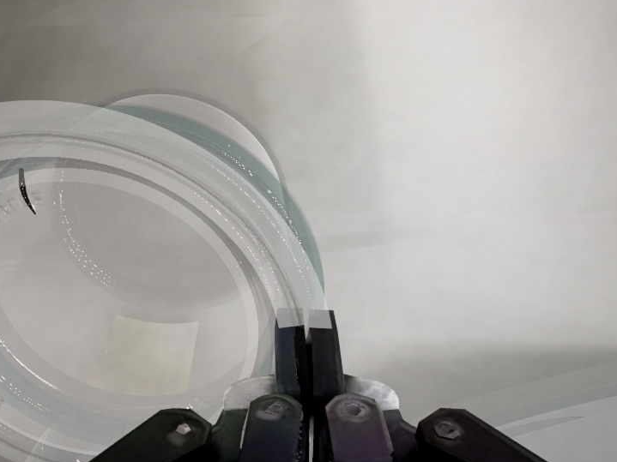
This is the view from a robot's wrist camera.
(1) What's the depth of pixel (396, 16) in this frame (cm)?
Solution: 25.3cm
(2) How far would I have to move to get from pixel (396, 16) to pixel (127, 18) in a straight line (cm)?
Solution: 9.8cm
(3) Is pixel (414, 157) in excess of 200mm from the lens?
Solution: yes
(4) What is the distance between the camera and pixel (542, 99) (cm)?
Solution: 26.6cm
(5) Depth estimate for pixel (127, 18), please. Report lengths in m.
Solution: 0.253m
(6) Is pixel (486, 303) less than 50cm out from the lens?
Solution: yes
